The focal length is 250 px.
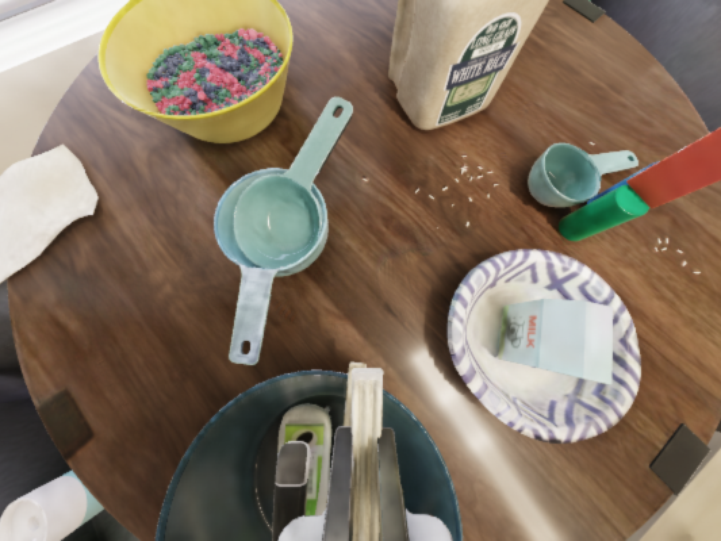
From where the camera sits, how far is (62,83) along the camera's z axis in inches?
24.08

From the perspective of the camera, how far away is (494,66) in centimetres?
23.5

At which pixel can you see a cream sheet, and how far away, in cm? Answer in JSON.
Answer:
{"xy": [41, 211], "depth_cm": 25.8}

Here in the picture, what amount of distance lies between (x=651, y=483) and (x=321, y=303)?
0.319 m

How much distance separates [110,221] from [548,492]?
1.570ft

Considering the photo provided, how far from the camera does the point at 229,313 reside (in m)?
0.240

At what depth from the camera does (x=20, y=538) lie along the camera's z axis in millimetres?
585

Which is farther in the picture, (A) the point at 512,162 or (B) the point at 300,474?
(A) the point at 512,162

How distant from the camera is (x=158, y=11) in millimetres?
259

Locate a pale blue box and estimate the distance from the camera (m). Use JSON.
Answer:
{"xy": [567, 337], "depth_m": 0.172}

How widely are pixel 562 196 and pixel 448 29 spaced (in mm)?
171

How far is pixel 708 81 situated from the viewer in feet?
2.883

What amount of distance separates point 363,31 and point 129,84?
273 millimetres

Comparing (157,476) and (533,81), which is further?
(533,81)

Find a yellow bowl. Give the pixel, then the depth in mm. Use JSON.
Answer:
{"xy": [118, 69], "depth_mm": 239}

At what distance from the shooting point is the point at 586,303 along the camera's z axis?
17.1 cm

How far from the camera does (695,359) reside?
0.235 meters

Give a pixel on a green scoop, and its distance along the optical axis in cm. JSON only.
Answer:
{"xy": [283, 238], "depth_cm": 25.0}

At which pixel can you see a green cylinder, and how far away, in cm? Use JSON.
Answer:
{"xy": [608, 208], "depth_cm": 21.3}

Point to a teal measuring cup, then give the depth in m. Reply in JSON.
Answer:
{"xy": [562, 172], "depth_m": 0.270}

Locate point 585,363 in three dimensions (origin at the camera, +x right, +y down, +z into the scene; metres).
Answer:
(0.144, 0.060, 0.163)

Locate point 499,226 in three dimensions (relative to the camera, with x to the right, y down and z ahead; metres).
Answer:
(0.146, -0.046, 0.265)

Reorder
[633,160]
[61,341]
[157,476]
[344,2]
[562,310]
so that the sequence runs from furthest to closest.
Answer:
1. [344,2]
2. [633,160]
3. [61,341]
4. [157,476]
5. [562,310]
